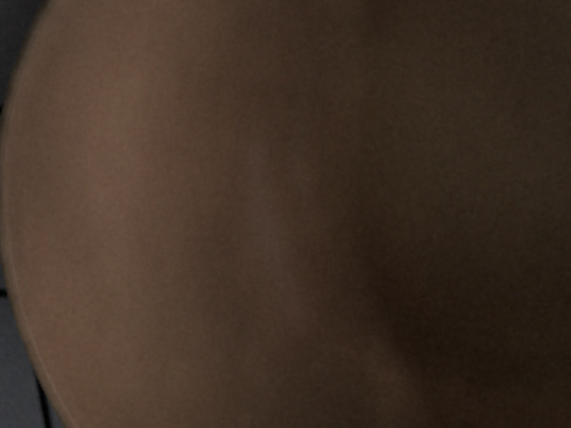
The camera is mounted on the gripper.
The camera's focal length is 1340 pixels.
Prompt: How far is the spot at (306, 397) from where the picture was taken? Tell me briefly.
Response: The spot at (306, 397) sits about 22.6 centimetres away.

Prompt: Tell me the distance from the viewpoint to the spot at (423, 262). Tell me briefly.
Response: 22.8 centimetres from the camera.

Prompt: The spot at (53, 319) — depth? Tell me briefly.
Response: Its depth is about 20.2 centimetres.

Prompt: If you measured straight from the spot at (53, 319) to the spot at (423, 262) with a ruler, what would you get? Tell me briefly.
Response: It comes to 6.4 centimetres.

